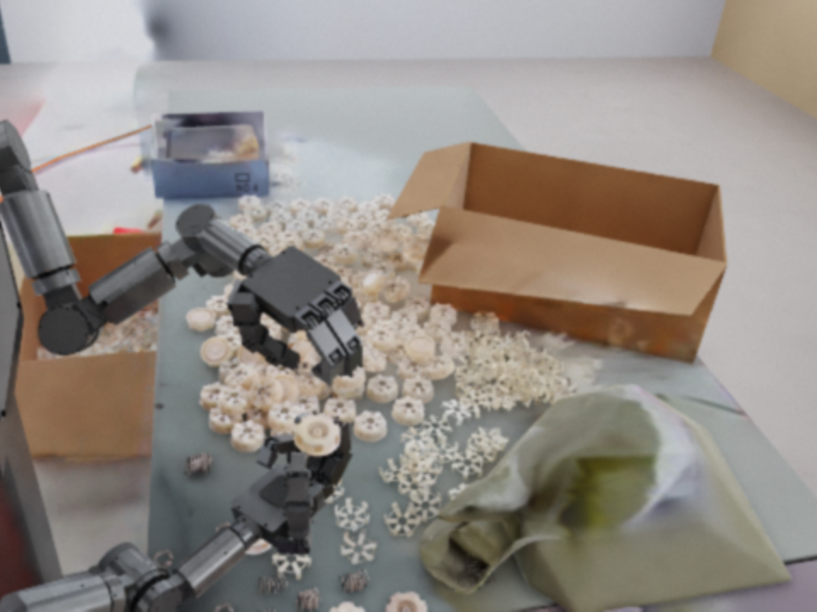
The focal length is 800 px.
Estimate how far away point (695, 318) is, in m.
1.718
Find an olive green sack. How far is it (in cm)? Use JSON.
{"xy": [627, 510], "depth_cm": 128.0}
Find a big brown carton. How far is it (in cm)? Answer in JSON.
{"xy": [554, 238], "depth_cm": 169.0}
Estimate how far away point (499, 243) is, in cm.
168.0
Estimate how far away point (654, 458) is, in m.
1.350
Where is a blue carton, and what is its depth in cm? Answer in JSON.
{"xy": [237, 164], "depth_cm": 228.3}
